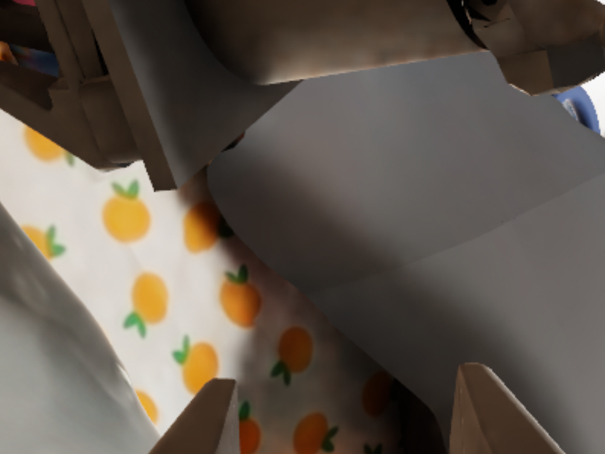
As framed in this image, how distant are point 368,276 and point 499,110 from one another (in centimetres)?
9.9

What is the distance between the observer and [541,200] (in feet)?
1.334

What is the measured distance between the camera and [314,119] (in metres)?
0.360

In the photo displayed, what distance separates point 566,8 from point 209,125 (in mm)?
76

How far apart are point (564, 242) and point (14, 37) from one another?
0.230m

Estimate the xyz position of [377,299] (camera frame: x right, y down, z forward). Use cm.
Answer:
(2.7, 2.6, 37.0)

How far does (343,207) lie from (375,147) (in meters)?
0.027

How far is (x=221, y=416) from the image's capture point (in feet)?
0.333

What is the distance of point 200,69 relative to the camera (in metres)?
0.209

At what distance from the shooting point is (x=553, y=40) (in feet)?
0.632

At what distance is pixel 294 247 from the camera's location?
1.188 ft

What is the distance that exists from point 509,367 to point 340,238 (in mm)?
81

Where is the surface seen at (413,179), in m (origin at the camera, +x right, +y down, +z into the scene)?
(0.041, -0.018, 0.379)

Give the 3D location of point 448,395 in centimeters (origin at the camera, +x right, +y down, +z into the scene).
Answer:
(5.4, 6.2, 37.5)

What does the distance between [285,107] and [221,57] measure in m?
0.142

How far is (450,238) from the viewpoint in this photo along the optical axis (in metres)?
0.378

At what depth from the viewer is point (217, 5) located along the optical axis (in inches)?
7.97

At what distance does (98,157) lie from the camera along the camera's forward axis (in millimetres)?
228
